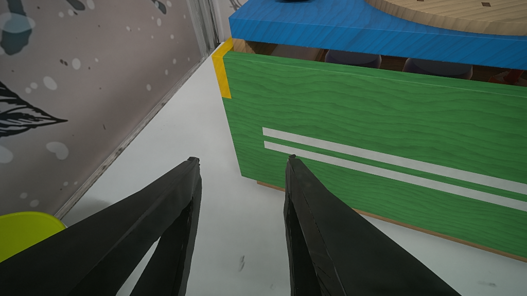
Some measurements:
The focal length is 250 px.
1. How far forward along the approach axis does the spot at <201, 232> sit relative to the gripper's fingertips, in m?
Around 0.064 m.
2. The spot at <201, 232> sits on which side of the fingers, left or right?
Left.
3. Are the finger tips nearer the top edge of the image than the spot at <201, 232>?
Yes.
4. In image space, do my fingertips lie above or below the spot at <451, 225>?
Above.
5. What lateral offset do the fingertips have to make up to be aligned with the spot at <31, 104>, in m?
0.234 m to the left.
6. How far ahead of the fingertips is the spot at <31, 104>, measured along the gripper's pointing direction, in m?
Around 0.166 m.
